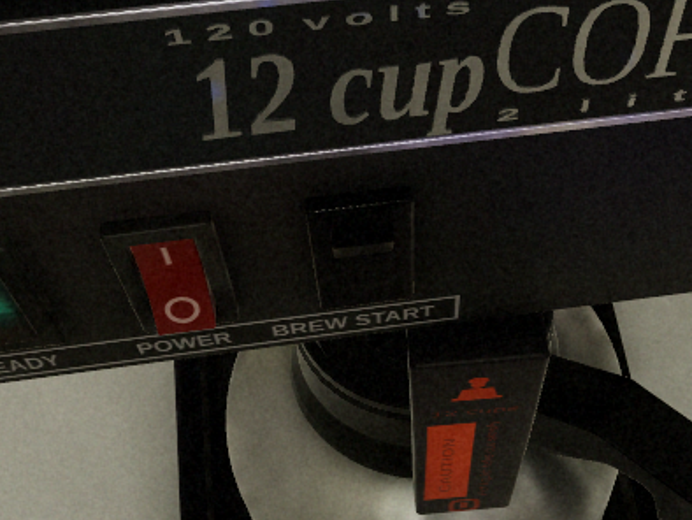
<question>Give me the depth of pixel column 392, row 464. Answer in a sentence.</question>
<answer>Pixel column 392, row 464 appears at a camera distance of 15.3 in.</answer>
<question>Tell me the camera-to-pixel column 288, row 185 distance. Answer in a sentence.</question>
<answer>Measured from the camera, pixel column 288, row 185 is 5.9 in away.</answer>
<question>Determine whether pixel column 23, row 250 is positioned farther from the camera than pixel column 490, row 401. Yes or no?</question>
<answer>no</answer>
